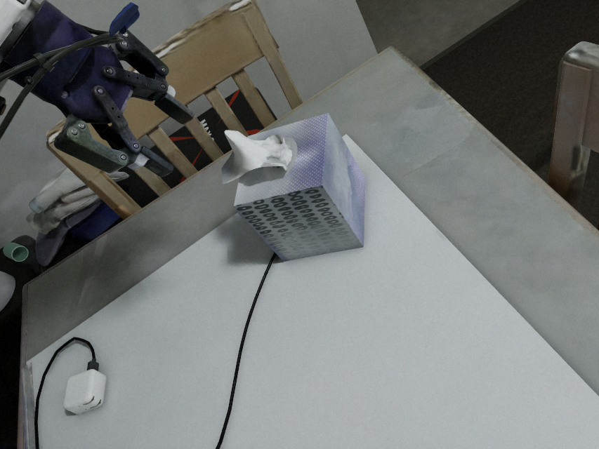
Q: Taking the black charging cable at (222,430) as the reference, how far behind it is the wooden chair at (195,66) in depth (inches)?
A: 13.3
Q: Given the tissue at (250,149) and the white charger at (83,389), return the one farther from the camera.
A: white charger
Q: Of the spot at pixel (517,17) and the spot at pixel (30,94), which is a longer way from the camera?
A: spot at pixel (517,17)
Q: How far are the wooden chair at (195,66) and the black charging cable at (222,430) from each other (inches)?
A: 24.2
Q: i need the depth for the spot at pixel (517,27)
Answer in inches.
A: 73.7
